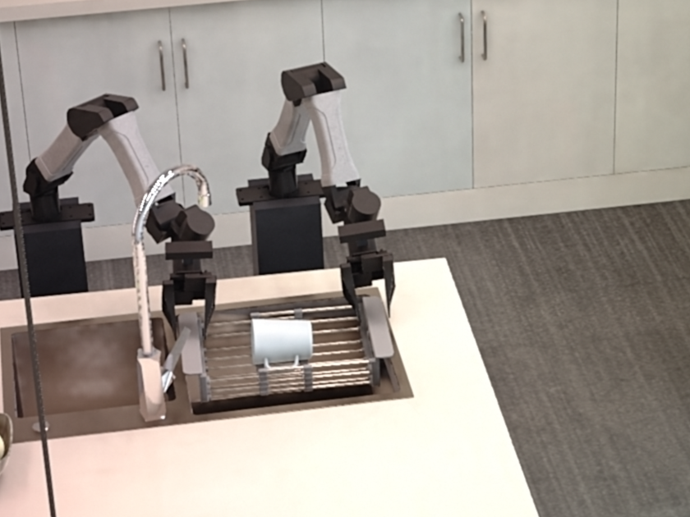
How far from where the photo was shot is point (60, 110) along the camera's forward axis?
20.235 feet

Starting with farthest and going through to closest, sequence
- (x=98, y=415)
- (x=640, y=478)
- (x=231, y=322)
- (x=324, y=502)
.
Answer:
(x=640, y=478)
(x=231, y=322)
(x=98, y=415)
(x=324, y=502)

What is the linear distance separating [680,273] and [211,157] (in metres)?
1.300

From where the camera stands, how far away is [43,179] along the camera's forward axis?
4.764m

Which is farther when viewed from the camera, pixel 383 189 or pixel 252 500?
pixel 383 189

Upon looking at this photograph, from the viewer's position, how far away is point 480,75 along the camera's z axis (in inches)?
248.05

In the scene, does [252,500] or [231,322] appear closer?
[252,500]

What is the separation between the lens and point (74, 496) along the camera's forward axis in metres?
4.049

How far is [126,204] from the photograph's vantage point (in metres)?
6.333

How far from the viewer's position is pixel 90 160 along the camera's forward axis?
6.252 metres

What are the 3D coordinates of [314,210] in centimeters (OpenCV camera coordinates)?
(-6.5, -10.1, 488.3)

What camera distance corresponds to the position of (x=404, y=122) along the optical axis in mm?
6336

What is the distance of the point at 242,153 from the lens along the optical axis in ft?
20.702

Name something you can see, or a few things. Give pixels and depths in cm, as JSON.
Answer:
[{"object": "grey dish rack", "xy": [192, 357], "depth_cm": 442.7}, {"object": "chrome faucet", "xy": [151, 380], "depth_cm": 420.7}, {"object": "cupboard door", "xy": [541, 33], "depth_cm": 626.6}, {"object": "light blue container", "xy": [296, 340], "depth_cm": 449.0}]

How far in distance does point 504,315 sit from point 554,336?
16.7 centimetres

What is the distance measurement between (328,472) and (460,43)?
2384 millimetres

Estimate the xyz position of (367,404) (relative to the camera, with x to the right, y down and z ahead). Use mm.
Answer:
(41, 269, 4268)

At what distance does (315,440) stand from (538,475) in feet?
4.500
